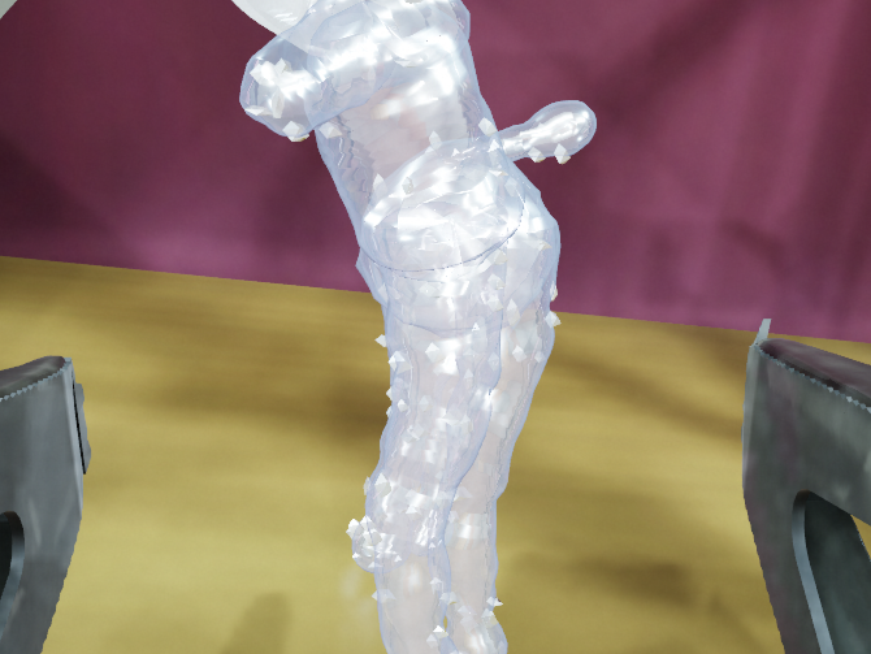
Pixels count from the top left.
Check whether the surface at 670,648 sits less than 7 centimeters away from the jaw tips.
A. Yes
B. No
B
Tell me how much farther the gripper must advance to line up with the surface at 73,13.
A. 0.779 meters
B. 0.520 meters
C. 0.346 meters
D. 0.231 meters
D
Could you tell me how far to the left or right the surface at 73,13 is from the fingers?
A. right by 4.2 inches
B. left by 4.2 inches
B
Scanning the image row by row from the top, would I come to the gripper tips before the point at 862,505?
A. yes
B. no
A
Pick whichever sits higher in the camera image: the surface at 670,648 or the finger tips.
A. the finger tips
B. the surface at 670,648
A
